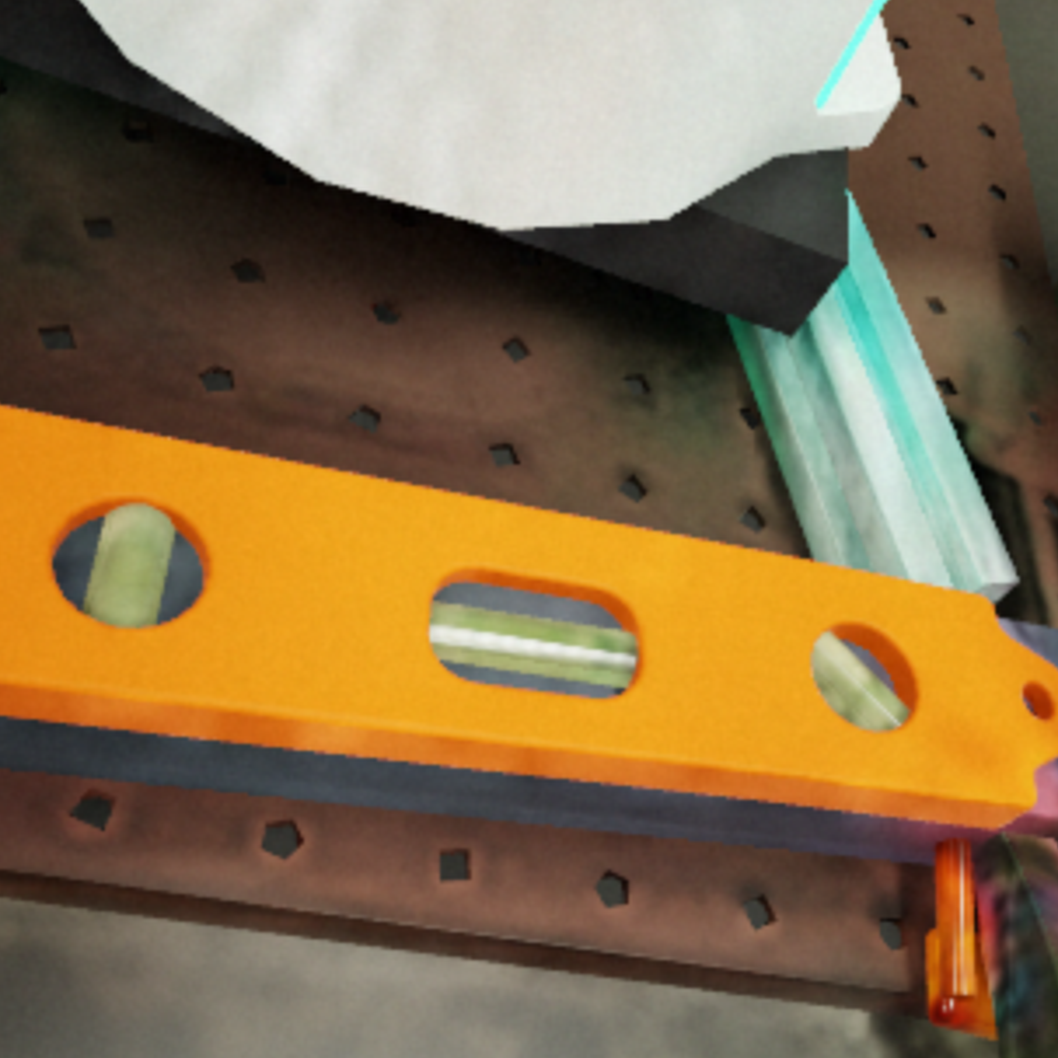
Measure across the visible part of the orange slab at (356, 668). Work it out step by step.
True size ≈ 4.7 cm
Edges: (343, 802), (376, 479)
Size in pixels = sqrt((376 - 343)^2 + (802 - 479)^2) = 325 px
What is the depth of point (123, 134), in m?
0.26
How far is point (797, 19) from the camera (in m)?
0.23
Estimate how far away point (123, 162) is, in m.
0.26
